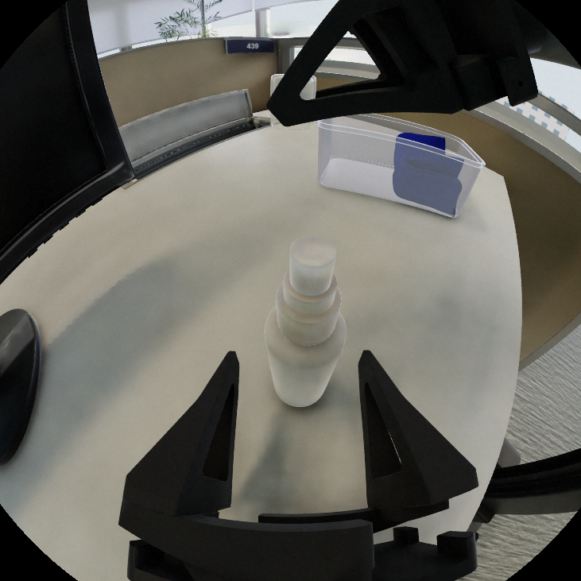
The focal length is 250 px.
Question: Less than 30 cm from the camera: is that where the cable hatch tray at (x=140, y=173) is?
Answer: No.

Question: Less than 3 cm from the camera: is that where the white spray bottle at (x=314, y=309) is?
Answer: No.

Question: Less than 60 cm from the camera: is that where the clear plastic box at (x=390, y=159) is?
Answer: Yes.

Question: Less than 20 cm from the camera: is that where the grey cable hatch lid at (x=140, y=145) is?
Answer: No.

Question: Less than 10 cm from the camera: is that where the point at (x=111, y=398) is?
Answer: No.

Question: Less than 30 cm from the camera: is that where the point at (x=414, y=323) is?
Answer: Yes.

